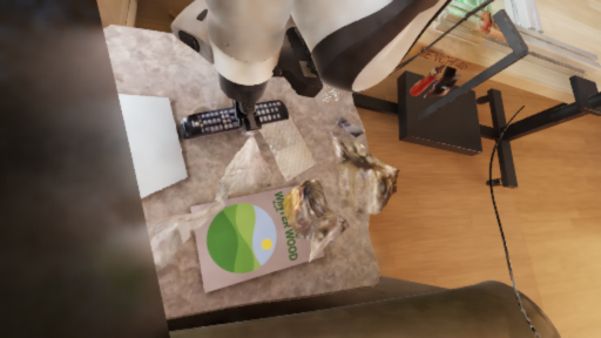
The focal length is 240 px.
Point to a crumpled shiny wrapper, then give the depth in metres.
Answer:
(315,222), 0.441 metres

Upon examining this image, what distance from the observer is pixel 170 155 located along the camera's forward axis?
1.478 feet

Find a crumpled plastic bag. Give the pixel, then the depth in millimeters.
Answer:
(365, 170), 520 millimeters

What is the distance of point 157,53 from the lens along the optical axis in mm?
497

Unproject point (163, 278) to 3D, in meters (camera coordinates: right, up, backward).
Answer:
(-0.233, -0.187, -0.405)

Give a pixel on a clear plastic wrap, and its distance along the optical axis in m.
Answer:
(161, 241), 0.393 m

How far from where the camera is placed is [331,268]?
0.484 m

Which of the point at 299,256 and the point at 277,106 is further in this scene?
the point at 277,106

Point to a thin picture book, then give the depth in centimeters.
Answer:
(224,258), 43.1 centimeters

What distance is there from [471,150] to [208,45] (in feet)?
4.316

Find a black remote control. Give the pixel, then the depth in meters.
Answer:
(218,126), 0.454 meters

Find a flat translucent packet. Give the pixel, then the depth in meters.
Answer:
[289,160], 0.506 meters

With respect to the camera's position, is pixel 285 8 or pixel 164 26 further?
pixel 164 26

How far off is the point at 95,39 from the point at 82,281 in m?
0.330

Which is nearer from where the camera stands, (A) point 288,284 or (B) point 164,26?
(A) point 288,284

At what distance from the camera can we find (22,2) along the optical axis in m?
0.168

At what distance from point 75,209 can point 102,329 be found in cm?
8.3

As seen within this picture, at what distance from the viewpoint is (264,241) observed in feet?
1.497

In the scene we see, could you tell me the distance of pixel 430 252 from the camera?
1.179 m

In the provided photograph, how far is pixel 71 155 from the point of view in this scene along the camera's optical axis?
17.8cm

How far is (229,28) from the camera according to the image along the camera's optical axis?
0.233m

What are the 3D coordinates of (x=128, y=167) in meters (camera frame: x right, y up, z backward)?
(-0.227, 0.002, -0.313)

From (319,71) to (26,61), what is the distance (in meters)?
0.222
